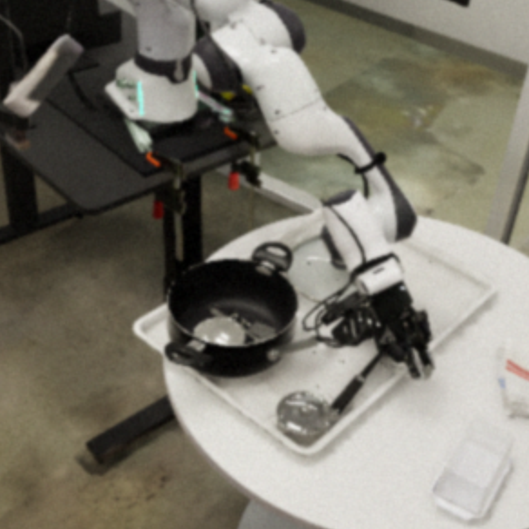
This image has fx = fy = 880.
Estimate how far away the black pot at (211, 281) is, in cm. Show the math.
Real size ≈ 25.1 cm
Edge pixels: (166, 309), (298, 309)
Size in pixels = 298 − 166 = 132 px
Depth = focal length × real size ÷ size in pixels = 880 × 25.1 ÷ 132 = 167.3 cm
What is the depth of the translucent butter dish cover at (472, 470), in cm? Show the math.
Real size ≈ 15.0 cm
Edge pixels: (456, 505), (495, 425)
Size in pixels = √((495 − 456)² + (505 − 425)²) = 89 px
Depth = focal length × real size ÷ size in pixels = 880 × 15.0 ÷ 89 = 148.3 cm
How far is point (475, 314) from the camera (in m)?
1.841
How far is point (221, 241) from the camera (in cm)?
309.8
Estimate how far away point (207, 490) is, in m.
2.256
